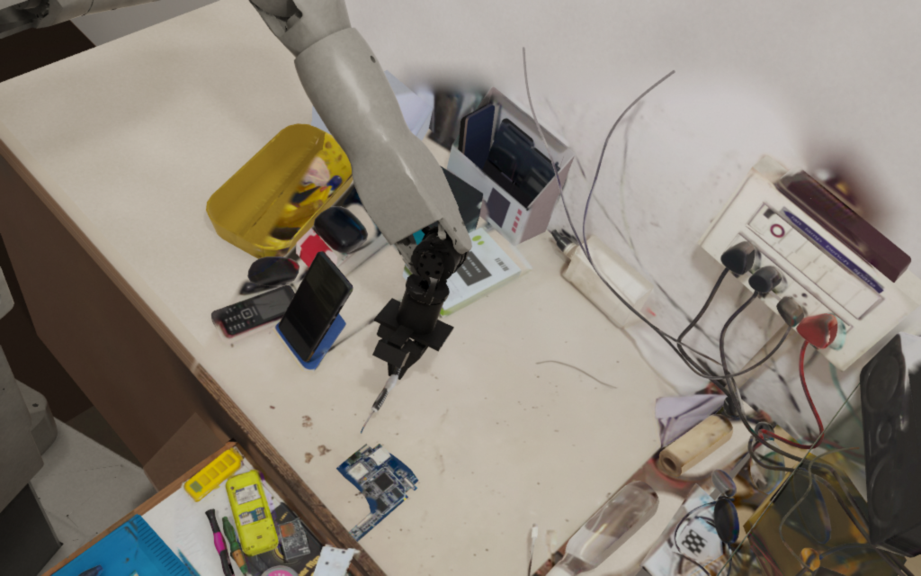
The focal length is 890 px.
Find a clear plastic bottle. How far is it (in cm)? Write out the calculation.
Position in the image: (618, 511)
Endpoints: (588, 520), (615, 549)
Size in pixels = √((615 − 588)² + (549 − 520)²) = 40 px
True size ≈ 5.4 cm
Depth = focal length × true size ÷ size in pixels = 890 × 5.4 ÷ 40 = 120.2 cm
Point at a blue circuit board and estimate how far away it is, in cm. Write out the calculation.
Position in the image: (388, 489)
Endpoints: (344, 460), (390, 512)
Size in pixels = √((390 − 344)² + (512 − 460)²) = 69 px
True size ≈ 10.0 cm
Depth = focal length × true size ÷ size in pixels = 890 × 10.0 ÷ 69 = 129.0 cm
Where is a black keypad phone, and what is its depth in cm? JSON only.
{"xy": [242, 311], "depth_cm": 138.4}
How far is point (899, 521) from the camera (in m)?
1.01
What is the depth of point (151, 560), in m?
1.15
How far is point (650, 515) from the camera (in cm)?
126.6
